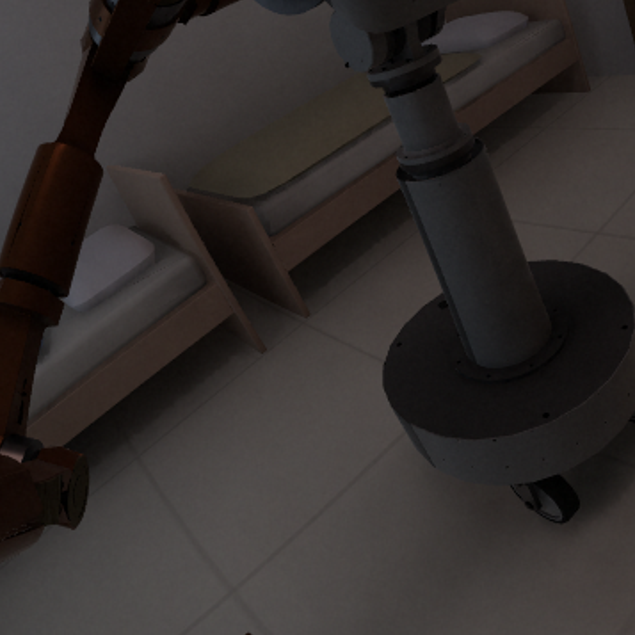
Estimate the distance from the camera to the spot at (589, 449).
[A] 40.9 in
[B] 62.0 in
[A]
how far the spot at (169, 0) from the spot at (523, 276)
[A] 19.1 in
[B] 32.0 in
[B]
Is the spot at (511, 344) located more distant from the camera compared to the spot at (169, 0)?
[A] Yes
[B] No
[A]
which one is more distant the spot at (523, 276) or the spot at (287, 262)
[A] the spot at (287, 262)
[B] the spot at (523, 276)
[A]
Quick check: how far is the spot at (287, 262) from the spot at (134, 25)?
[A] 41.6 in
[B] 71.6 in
[B]
